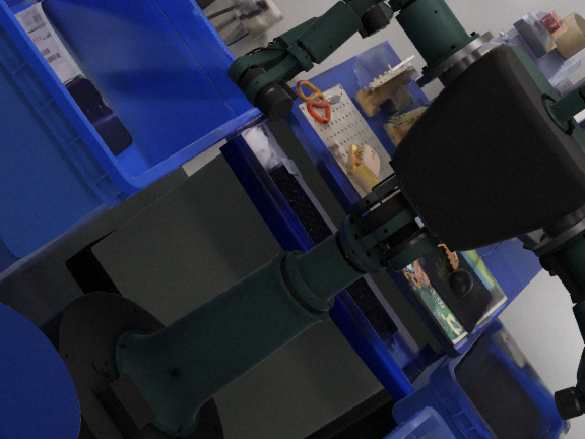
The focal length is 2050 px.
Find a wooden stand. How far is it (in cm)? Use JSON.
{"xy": [389, 88], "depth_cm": 463.9}
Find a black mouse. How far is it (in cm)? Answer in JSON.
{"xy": [460, 277], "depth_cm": 444.4}
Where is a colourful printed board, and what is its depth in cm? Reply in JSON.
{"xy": [435, 303], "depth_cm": 434.3}
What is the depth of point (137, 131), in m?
4.482
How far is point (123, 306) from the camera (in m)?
4.299
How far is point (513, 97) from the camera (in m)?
3.696
